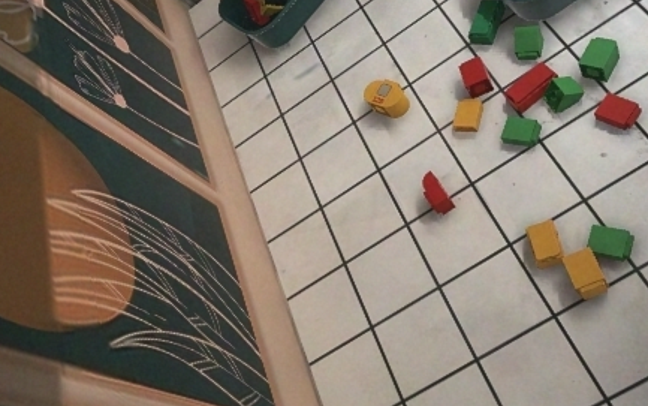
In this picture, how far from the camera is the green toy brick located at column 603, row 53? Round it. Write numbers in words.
Eighty centimetres.

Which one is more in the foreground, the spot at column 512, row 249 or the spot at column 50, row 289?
The spot at column 50, row 289.

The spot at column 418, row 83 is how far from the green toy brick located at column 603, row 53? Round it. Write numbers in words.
Twenty-six centimetres.

